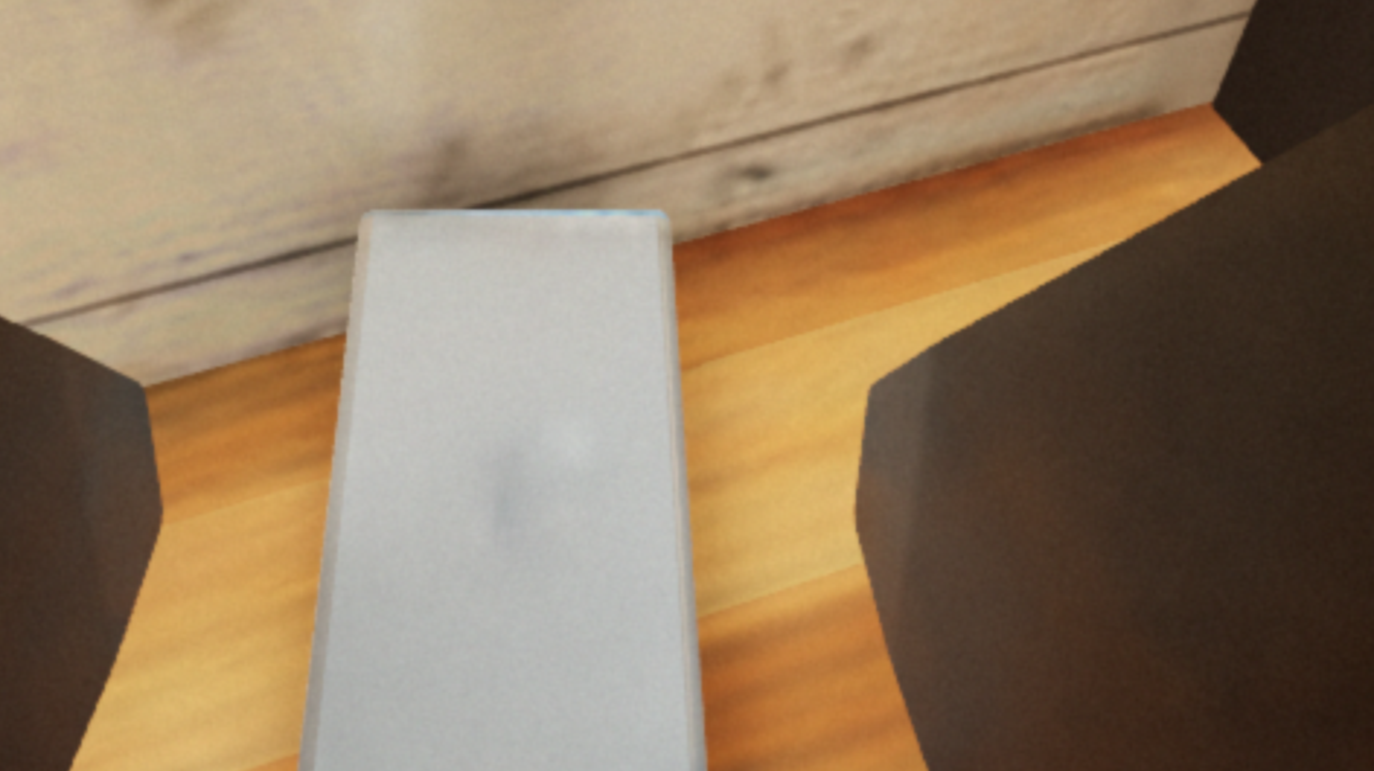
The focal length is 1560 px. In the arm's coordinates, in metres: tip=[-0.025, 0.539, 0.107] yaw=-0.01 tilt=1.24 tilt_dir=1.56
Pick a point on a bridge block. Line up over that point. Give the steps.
Bridge block: at (467, 458)
Spot straight below the gripper: (514, 586)
Gap right in the image ~ -0.004 m
Gap up in the image ~ 0.012 m
Image right, in the arm's axes = (cos(yaw), sin(yaw)) = (cos(-0.01), sin(-0.01)) = (1.000, -0.010)
Image up, in the arm's axes = (-sin(yaw), cos(yaw)) = (0.010, 1.000)
Move = gap right * image right + gap up * image up = -0.004 * (1.000, -0.010) + 0.012 * (0.010, 1.000) = (-0.004, 0.012) m
Goal = tip + move = (-0.025, 0.539) + (-0.004, 0.012) = (-0.029, 0.551) m
Length of the move = sqrt((-0.004)**2 + 0.012**2) = 0.013 m
Lined up before moving (within 0.02 m)? 0.013 < 0.02, so yes
